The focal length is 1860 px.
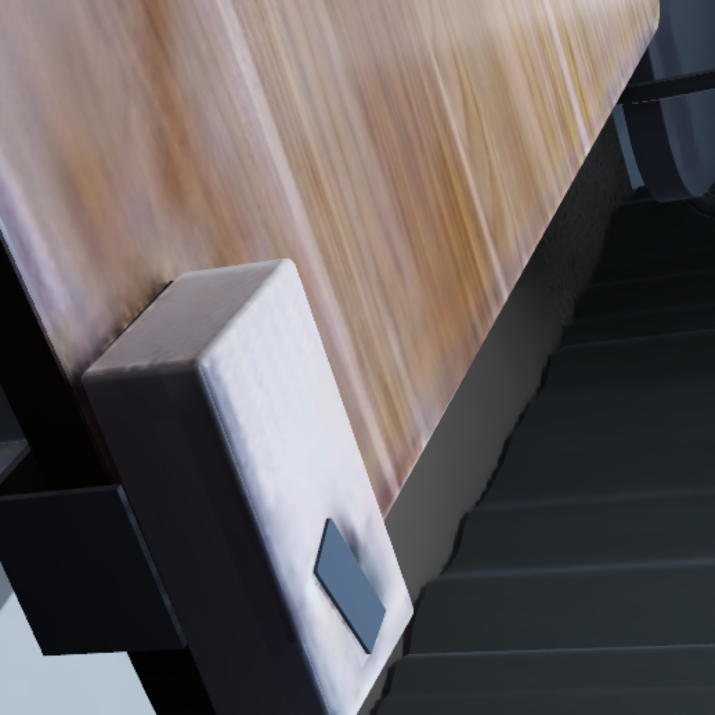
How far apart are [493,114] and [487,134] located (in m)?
0.015

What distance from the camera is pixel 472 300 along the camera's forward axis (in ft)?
2.788

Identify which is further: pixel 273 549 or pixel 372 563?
pixel 372 563

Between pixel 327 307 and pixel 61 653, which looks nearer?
pixel 61 653

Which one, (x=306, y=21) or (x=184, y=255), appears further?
(x=306, y=21)

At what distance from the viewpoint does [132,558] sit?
22.66 inches

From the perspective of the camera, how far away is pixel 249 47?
68.3cm

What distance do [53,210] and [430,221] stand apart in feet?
0.944

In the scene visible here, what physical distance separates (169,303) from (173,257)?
0.115ft

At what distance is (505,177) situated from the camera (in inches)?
35.70

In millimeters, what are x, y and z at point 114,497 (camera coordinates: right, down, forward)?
(-74, 43, 565)

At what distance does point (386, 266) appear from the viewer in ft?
2.524

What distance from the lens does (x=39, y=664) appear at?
1552 millimetres

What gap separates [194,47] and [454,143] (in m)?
0.230

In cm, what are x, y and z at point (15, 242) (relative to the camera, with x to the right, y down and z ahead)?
(-9.9, -3.3, 53.8)

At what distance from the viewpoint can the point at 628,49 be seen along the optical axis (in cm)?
112.1

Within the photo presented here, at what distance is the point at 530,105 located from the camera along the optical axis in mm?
951
